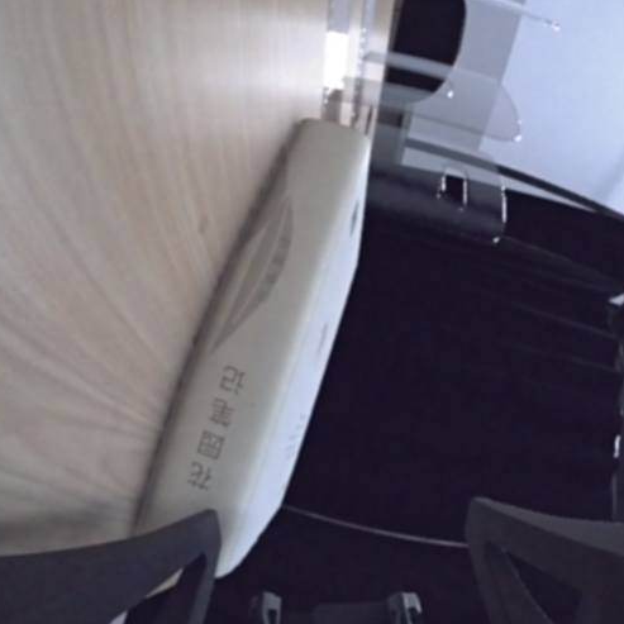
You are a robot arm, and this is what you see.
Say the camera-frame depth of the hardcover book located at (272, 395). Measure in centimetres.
roughly 12.5 centimetres
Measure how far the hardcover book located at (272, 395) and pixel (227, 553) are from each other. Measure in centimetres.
roughly 6.5 centimetres
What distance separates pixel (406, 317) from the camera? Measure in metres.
roughly 1.555 metres
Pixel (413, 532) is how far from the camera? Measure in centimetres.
roughly 117.1 centimetres
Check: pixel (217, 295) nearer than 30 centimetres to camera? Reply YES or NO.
YES
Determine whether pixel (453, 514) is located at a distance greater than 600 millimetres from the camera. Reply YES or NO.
YES
